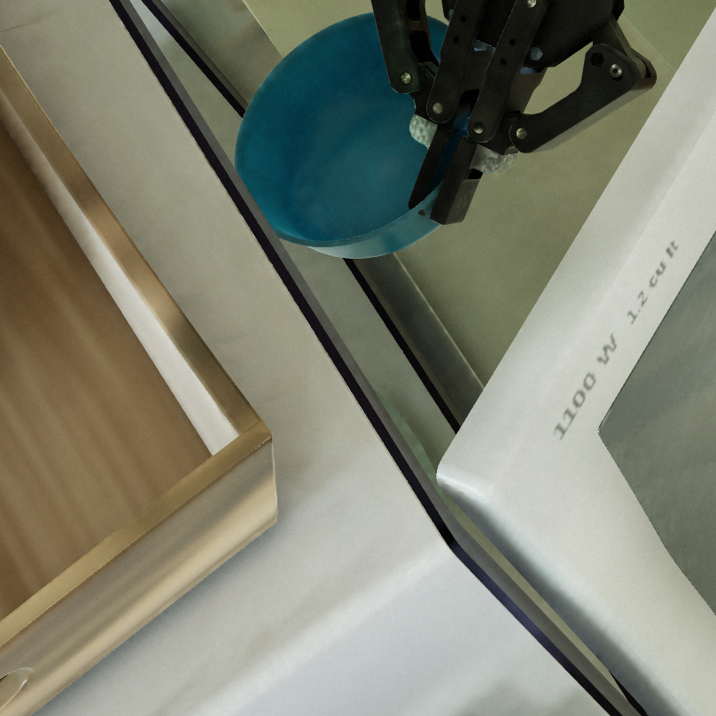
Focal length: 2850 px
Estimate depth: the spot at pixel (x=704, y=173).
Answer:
About 96 centimeters
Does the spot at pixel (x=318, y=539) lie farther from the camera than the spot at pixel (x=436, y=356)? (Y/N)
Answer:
N
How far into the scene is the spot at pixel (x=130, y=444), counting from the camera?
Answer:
About 98 centimeters
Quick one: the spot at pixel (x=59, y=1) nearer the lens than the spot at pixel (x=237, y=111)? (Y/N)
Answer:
Y
